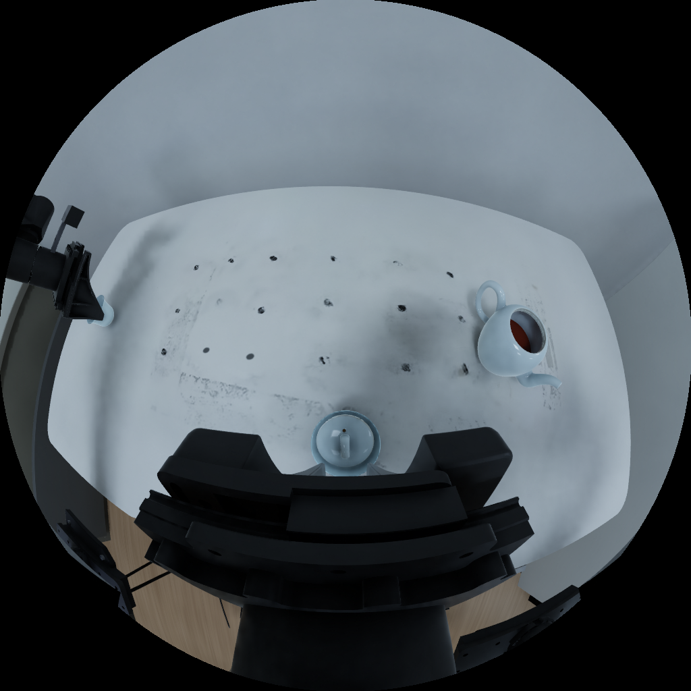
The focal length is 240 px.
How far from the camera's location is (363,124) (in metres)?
0.28

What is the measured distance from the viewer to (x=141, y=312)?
28.6 cm

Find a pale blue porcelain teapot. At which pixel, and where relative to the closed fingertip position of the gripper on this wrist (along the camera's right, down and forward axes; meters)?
[518, 349], offset (0.153, -0.079, 0.027)

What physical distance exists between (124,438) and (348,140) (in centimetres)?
59.0

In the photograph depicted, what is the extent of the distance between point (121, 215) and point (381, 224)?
0.75 meters

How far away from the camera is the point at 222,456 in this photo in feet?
0.14

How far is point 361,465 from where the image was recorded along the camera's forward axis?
17.9 centimetres

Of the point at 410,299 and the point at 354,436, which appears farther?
the point at 410,299

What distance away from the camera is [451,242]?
31.6 cm

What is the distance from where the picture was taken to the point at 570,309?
275 mm

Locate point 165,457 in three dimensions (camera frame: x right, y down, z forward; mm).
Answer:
(-218, 135, 209)

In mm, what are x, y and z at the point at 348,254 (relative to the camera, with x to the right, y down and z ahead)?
(4, -123, 306)

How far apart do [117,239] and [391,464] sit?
0.78 meters

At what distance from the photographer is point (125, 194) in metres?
0.35

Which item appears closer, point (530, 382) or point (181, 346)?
point (530, 382)

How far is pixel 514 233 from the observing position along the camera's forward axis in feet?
1.09

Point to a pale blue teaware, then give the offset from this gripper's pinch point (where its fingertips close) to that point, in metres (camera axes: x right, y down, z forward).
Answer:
(347, 438), offset (0.001, -0.013, 0.022)

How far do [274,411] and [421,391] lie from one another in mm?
154

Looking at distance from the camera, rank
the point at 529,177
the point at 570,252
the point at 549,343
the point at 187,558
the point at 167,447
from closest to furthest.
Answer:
the point at 187,558 → the point at 167,447 → the point at 549,343 → the point at 529,177 → the point at 570,252
